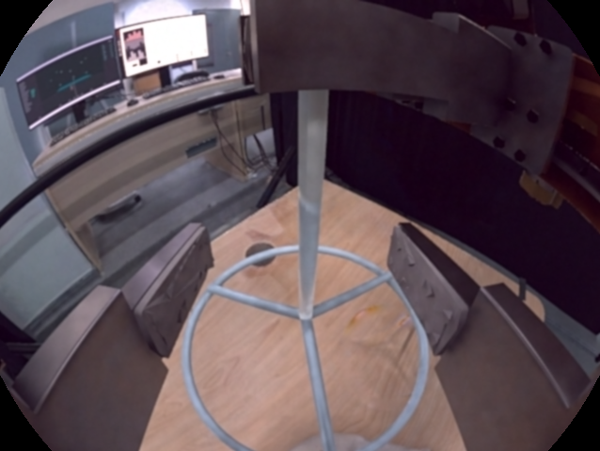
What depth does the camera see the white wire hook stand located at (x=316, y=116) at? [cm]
Around 4.3 centimeters.
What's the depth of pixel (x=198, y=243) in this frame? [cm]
I'd estimate 6.2 centimeters.
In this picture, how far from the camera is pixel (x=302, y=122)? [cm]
Maybe 4.5 centimeters.
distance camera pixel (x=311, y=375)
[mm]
It's roughly 85 millimeters from the lens.
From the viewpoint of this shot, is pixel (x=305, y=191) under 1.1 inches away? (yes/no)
no
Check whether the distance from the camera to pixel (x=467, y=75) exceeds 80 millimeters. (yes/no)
no
